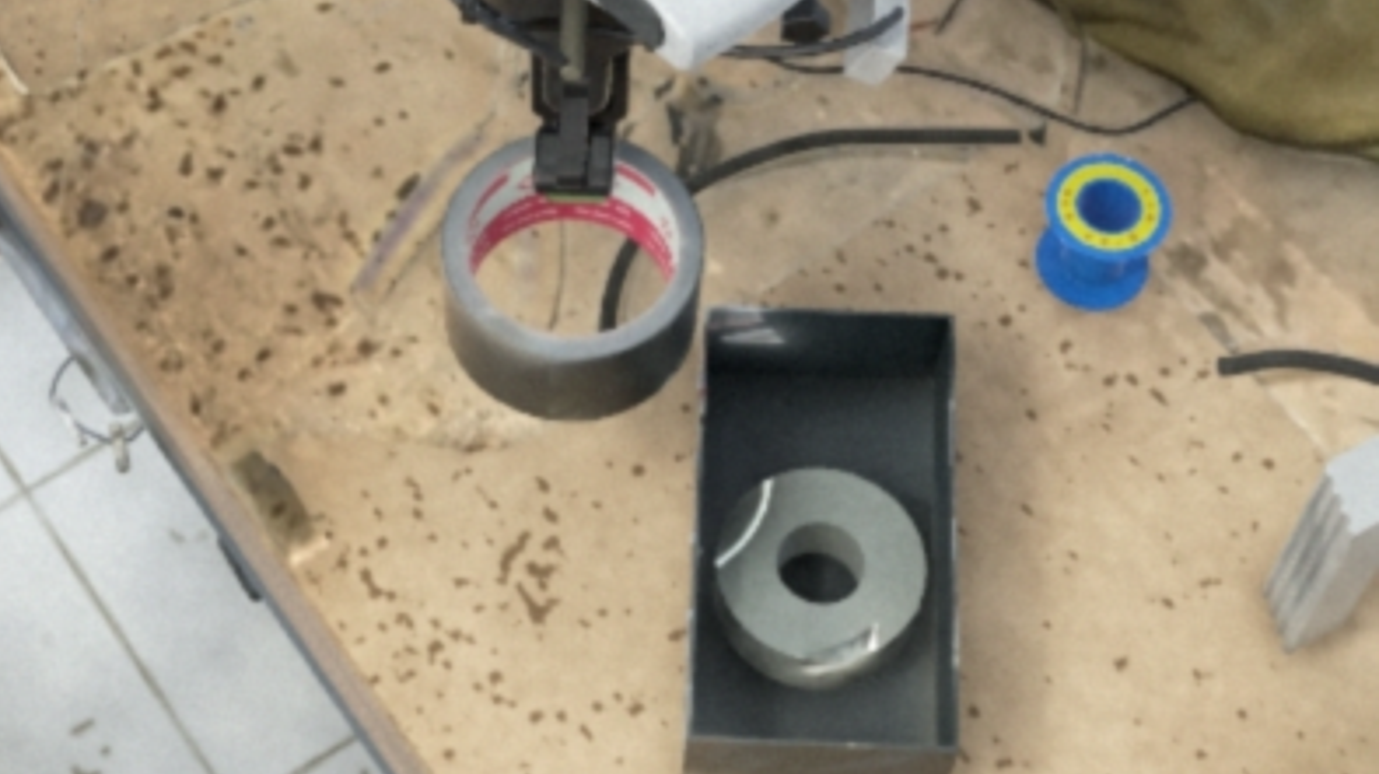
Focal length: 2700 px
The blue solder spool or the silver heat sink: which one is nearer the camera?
silver heat sink
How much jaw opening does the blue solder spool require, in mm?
43
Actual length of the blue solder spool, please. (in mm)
66
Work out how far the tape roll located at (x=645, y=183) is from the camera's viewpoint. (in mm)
1015
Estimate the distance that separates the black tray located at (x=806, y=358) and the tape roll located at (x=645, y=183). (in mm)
130
